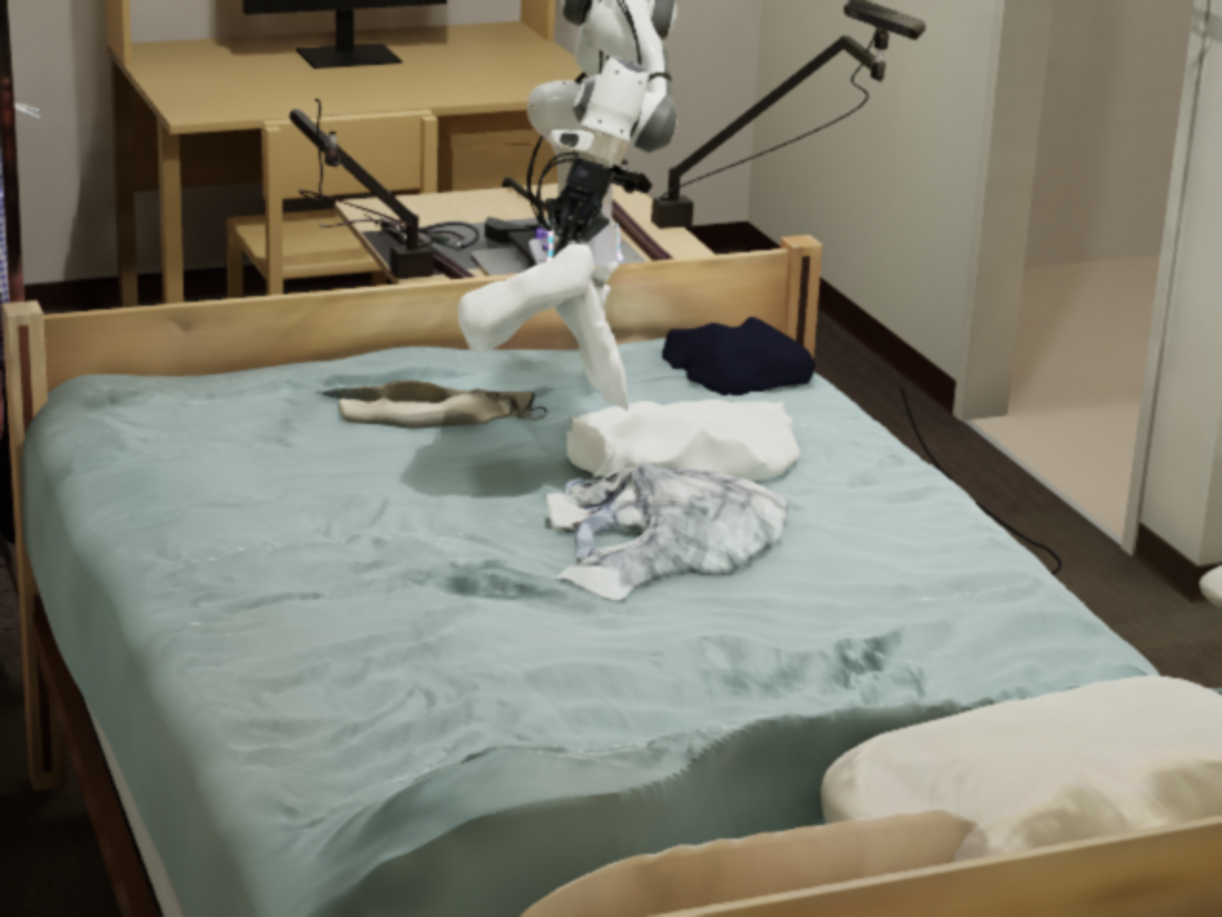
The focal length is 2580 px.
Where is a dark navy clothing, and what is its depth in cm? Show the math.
Position in the image: (724, 365)
Endpoints: (672, 366), (805, 347)
Span in pixels = sqrt((805 - 672)^2 + (366 - 347)^2) = 134 px
Actual span ≈ 25.9 cm
Depth = focal length * actual span / span in pixels = 2580 * 25.9 / 134 = 498.7 cm
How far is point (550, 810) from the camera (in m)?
3.256
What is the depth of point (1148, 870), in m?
3.217
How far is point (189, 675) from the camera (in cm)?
380.3
